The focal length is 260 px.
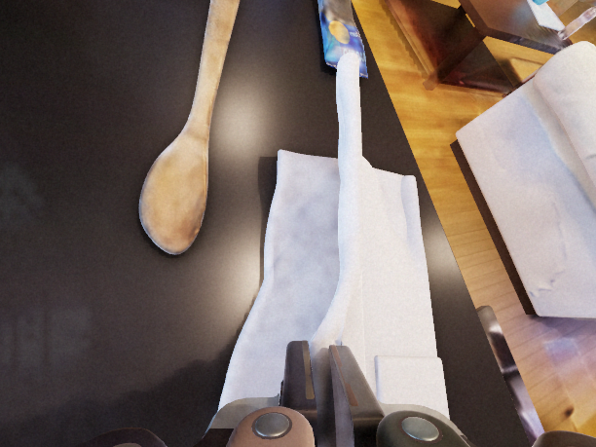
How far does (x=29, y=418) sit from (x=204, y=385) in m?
0.077

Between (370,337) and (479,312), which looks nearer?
(370,337)

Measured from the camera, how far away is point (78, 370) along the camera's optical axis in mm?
133

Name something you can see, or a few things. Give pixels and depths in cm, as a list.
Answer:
- wooden spoon (178, 180): 17.4 cm

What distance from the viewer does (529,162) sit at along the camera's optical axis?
1.200 m

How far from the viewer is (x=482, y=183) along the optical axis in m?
1.400

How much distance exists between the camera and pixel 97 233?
0.155 m

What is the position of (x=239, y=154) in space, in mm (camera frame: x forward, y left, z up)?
(205, 47, 55)

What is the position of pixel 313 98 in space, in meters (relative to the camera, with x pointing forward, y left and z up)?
(0.252, -0.015, 0.122)

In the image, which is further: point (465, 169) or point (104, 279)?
point (465, 169)

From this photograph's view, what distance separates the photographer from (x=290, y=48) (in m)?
0.265

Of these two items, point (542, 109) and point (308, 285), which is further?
point (542, 109)

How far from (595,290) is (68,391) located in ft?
5.337

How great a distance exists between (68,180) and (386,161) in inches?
9.88

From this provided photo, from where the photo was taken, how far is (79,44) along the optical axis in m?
0.191

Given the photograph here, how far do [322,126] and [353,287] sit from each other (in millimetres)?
185

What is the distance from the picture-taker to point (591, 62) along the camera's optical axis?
0.986 m

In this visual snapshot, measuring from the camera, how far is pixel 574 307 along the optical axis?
1.116m
